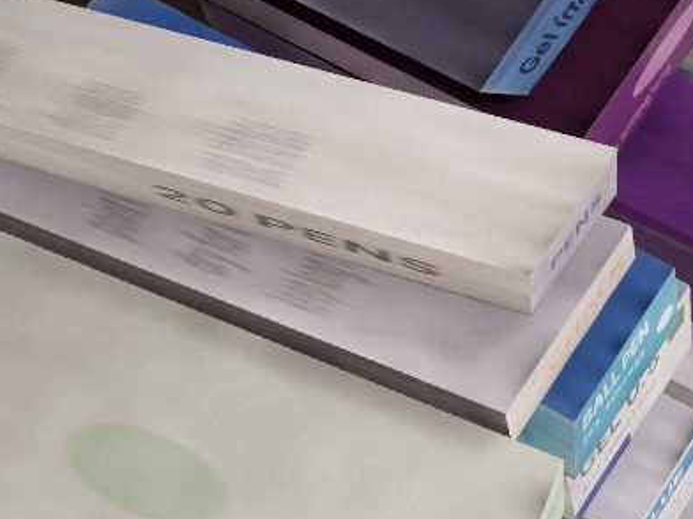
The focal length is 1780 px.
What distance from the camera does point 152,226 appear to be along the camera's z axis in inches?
14.46

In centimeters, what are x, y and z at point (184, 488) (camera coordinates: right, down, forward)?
(-3.2, 4.5, 35.3)

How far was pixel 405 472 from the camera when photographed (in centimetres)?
34.6

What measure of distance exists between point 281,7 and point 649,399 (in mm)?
124

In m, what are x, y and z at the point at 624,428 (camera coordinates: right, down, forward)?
(0.063, 0.038, 0.399)

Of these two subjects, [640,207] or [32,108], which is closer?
[32,108]

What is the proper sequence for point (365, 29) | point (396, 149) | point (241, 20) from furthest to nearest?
1. point (241, 20)
2. point (365, 29)
3. point (396, 149)

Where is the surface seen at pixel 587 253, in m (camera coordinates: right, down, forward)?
(0.047, -0.001, 0.347)

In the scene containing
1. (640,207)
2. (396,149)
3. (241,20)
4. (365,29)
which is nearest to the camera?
(396,149)

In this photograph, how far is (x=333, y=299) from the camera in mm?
353

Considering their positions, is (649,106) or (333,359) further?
(649,106)

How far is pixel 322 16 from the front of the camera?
408 millimetres

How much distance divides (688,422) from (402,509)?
0.316 feet

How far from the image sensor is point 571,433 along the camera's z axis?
354 mm

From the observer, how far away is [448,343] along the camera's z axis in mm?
344

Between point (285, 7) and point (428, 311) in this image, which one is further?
point (285, 7)

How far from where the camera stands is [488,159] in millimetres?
334

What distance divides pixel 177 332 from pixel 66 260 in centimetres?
3.1

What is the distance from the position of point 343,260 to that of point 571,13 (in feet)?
0.264

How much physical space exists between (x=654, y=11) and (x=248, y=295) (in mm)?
114

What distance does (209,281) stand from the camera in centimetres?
35.9

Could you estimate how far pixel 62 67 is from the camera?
36.1 centimetres

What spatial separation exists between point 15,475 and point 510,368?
0.337 feet
